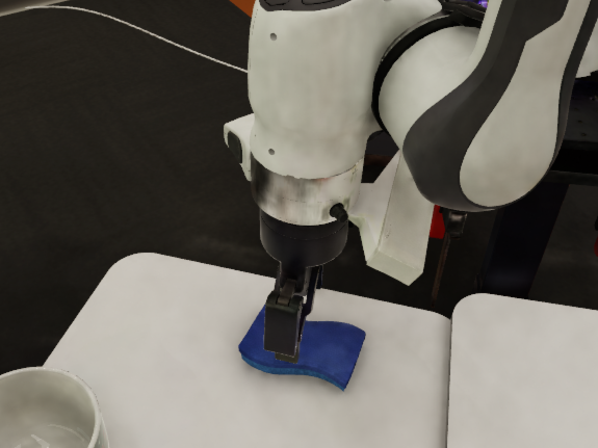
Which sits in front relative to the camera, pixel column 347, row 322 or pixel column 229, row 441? pixel column 229, row 441
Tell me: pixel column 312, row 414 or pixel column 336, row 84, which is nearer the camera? pixel column 336, row 84
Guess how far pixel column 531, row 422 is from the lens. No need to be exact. 25 in
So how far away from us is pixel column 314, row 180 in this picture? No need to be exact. 19 in
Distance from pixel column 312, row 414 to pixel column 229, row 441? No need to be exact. 3 in
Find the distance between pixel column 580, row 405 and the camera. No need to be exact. 25 in
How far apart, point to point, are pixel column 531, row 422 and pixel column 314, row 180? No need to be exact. 13 in
